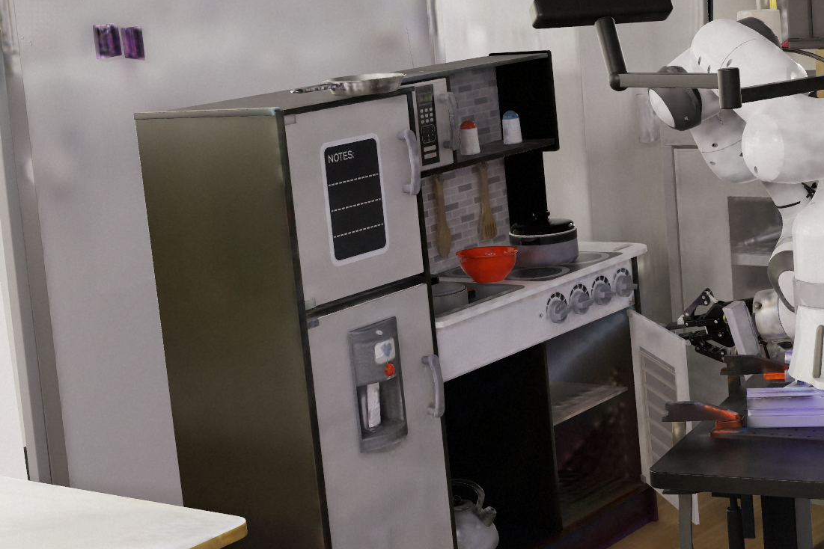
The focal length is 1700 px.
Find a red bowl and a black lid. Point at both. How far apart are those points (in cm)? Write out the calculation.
Red bowl: at (485, 262), depth: about 288.4 cm
Black lid: at (525, 227), depth: about 301.4 cm
Offset across the image: about 9.3 cm
Depth offset = 301.4 - 288.4 = 13.0 cm
Total distance = sqrt(offset across the image^2 + depth offset^2) = sqrt(9.3^2 + 13.0^2) = 16.0 cm
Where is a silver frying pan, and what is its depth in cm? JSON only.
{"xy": [345, 89], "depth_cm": 247.1}
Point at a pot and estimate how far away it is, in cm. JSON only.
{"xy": [536, 250], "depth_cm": 300.2}
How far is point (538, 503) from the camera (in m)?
2.947
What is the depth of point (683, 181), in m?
3.382
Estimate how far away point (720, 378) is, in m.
3.413
